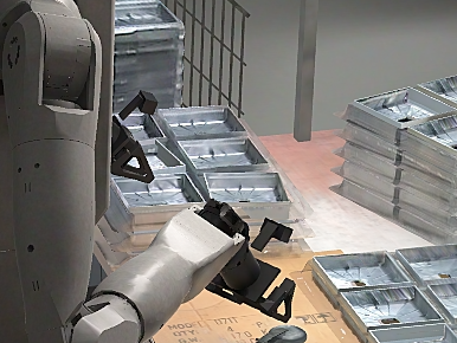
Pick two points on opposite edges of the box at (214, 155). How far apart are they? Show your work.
True size ≈ 13.8 cm
Edges: (184, 157), (260, 152)
Size in pixels = √((260 − 184)² + (157 − 152)²) = 76 px
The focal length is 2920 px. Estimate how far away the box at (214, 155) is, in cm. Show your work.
Distance from the camera = focal length × true size / size in pixels = 2920 × 13.8 / 76 = 530.2 cm
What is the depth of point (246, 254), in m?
4.36
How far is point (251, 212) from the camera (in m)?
4.91
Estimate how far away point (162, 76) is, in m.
5.72
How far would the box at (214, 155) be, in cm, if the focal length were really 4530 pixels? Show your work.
Distance from the camera = focal length × true size / size in pixels = 4530 × 13.8 / 76 = 822.6 cm
